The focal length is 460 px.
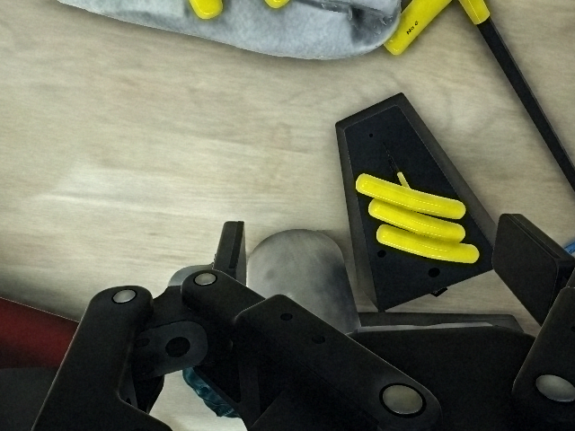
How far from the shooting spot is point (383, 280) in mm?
446

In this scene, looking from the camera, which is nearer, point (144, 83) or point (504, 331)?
point (504, 331)

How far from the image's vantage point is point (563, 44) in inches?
14.30

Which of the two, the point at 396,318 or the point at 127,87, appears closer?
the point at 127,87

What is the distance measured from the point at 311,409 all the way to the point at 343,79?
1.066 feet

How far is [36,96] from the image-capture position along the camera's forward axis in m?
0.356

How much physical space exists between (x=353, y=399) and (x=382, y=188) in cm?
24.0

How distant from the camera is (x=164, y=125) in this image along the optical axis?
37.8 cm

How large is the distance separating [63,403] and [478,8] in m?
0.355

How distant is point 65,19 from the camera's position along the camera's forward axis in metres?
0.326

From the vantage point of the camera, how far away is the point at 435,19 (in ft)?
1.131

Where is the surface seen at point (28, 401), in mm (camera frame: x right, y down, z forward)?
(-220, 158, 389)

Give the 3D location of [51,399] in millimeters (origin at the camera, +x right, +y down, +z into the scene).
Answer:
(-40, 31, 77)

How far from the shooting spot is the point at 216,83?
361 mm

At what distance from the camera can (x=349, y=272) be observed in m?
0.491

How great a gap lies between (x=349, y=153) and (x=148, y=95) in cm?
16.9

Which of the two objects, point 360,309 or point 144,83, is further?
point 360,309
